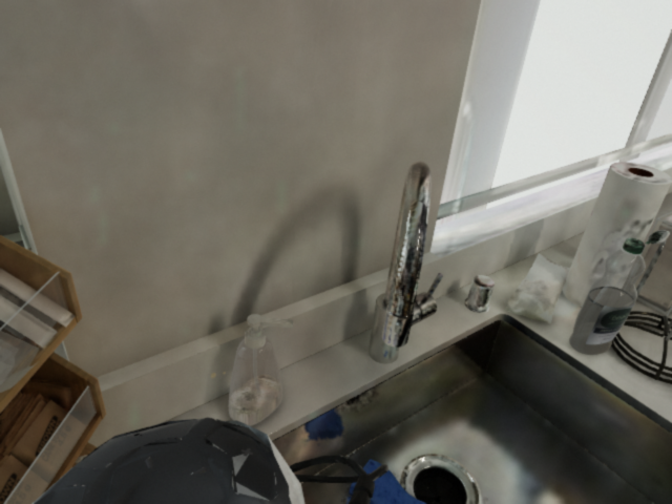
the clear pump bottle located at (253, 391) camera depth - 666 mm
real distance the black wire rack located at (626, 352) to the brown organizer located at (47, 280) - 889 mm
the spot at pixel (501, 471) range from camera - 858 mm
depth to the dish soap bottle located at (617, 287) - 809 mm
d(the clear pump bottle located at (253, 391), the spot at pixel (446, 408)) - 458 mm
